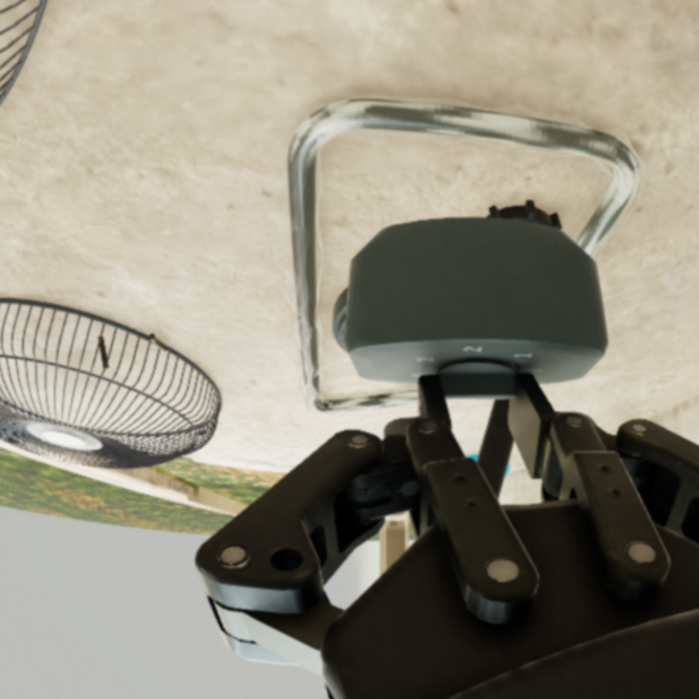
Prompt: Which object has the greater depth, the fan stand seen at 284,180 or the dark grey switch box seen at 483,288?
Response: the fan stand

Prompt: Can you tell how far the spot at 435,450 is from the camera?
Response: 0.112 meters

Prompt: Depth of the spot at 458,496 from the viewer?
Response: 0.088 meters

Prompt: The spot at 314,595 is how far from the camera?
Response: 0.079 meters

